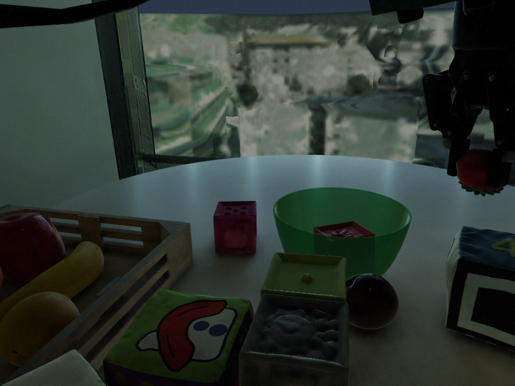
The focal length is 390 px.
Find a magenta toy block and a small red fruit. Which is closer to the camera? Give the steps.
Magenta toy block: at (241, 222), depth ≈ 50.7 cm
Small red fruit: at (478, 162), depth ≈ 37.4 cm
Comparison: 37.4 < 50.7
Answer: small red fruit
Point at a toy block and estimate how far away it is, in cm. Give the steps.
Pixel: (301, 268)
Opposite edges: (266, 274), (345, 278)
Size in the image = √((345 − 266)² + (278 − 274)²) = 79 px
Real size ≈ 5.3 cm
Distance = focal length × real size / size in the image = 390 × 5.3 / 79 = 26.2 cm
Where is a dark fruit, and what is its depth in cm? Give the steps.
Pixel: (381, 309)
Opposite edges: (372, 273), (372, 329)
Size in the image = 329 − 273 = 56 px
Real size ≈ 5.0 cm
Distance = focal length × real size / size in the image = 390 × 5.0 / 56 = 34.8 cm
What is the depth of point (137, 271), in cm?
37.7
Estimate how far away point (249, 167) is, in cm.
91.8
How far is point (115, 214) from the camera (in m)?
0.656
